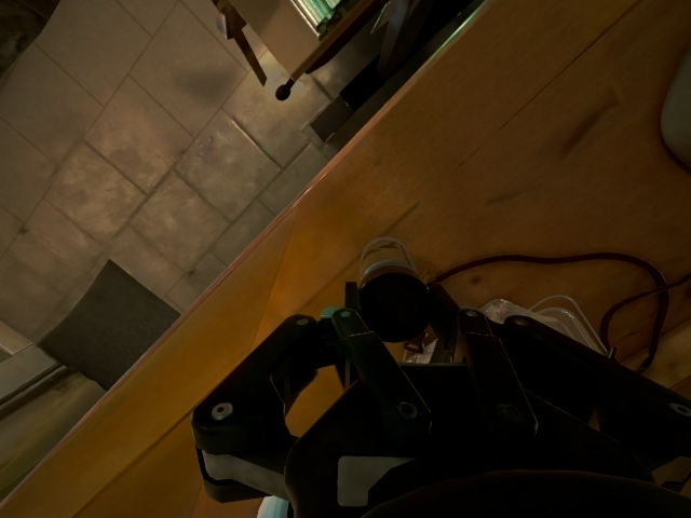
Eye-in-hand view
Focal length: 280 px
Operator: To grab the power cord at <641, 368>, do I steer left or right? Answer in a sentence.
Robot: Pretty sure it's right.
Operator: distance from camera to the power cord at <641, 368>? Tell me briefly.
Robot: Somewhere near 297mm.
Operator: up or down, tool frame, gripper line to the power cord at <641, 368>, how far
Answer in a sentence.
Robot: It's 129mm down.
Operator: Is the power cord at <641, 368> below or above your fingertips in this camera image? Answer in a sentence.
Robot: The power cord at <641, 368> appears below the fingertips in the camera image.
